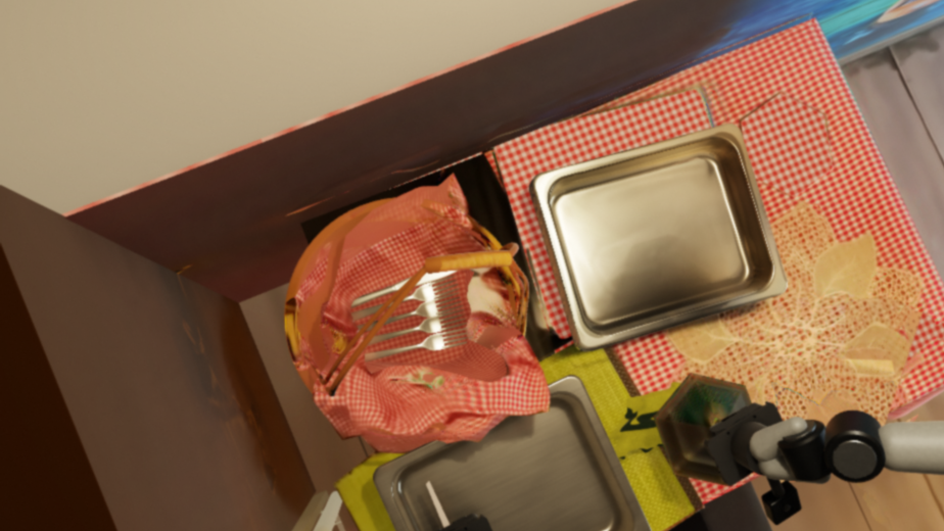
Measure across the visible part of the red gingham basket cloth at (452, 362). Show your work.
Physical size ~ 28.6 cm
Edge pixels: (327, 418), (521, 332)
Size in the image = sqrt((521 - 327)**2 + (418 - 332)**2) = 212 px
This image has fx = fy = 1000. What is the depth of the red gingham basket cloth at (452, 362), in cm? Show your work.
Distance = focal length * physical size / size in the image = 1000 * 28.6 / 212 = 134.9 cm
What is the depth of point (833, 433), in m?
1.102
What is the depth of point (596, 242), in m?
1.494
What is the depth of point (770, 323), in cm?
155.1
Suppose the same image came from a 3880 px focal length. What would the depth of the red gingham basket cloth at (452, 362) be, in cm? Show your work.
Distance = focal length * physical size / size in the image = 3880 * 28.6 / 212 = 523.4 cm
